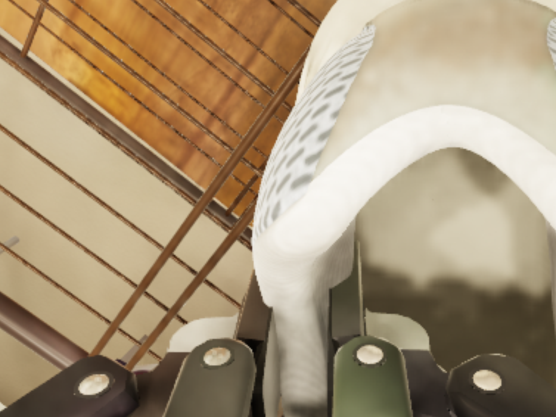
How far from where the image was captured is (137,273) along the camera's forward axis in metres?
1.816

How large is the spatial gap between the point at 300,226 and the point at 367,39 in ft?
0.140

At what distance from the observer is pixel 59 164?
1720mm

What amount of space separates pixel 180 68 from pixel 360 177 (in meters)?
0.521

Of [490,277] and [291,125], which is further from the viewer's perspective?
[490,277]

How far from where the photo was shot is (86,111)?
0.438 meters

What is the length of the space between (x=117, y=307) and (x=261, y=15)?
158.0cm

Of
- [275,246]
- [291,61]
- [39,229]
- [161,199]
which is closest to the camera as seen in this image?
[275,246]

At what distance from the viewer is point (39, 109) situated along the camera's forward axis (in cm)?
165.6

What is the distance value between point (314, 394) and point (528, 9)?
0.276ft

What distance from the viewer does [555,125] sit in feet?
0.212

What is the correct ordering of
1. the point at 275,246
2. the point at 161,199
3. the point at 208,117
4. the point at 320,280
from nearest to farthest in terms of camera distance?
1. the point at 275,246
2. the point at 320,280
3. the point at 208,117
4. the point at 161,199

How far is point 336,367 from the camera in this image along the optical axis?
0.294 feet

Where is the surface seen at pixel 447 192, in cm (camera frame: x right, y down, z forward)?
(4.5, -0.4, 14.3)

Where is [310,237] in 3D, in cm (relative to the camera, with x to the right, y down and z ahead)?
(0.4, 0.4, 7.2)

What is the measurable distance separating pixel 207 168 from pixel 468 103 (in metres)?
0.545

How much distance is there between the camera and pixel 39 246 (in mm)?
1906

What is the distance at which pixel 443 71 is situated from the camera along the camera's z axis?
72 millimetres

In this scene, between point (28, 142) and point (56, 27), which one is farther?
point (28, 142)

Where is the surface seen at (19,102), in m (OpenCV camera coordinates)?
(-0.712, -0.295, 1.667)

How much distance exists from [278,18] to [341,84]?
1.475 feet

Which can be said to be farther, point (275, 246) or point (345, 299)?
point (345, 299)

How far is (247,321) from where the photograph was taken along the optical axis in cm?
10.5
